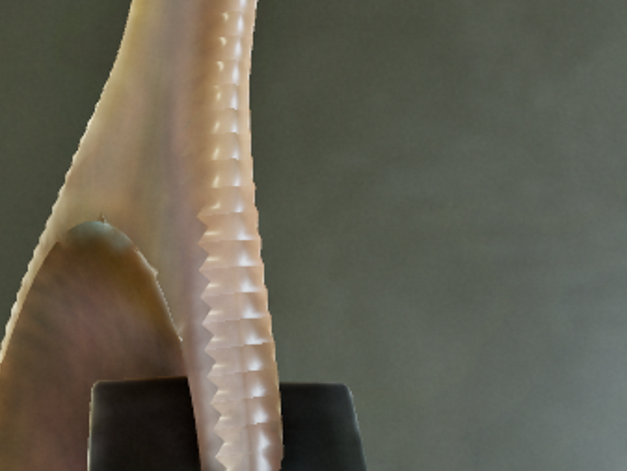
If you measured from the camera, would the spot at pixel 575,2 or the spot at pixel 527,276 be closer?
the spot at pixel 575,2

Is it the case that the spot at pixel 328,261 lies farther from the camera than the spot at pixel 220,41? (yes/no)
yes

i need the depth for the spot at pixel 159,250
0.085 metres

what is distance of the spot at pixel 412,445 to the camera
0.185 metres

